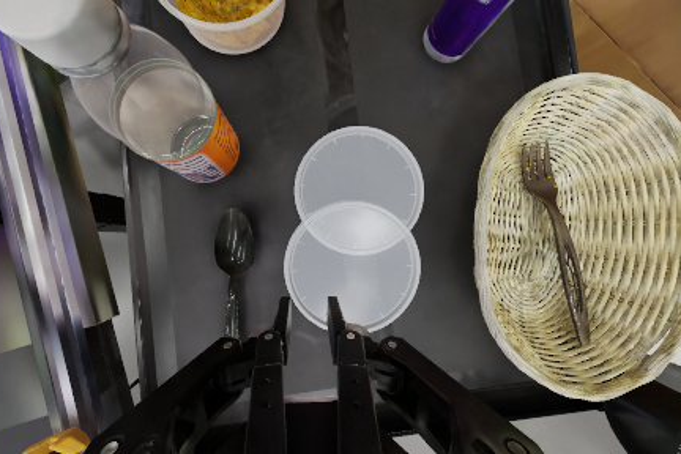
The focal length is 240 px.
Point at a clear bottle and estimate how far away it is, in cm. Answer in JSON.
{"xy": [158, 104], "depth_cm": 11.3}
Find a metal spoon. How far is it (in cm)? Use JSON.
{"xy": [230, 240], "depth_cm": 21.3}
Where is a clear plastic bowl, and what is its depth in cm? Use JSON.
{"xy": [246, 38], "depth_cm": 20.8}
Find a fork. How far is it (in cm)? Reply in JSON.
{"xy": [543, 186], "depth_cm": 21.3}
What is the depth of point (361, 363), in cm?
10.0
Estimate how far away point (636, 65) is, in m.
0.355
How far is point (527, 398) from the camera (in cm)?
20.7
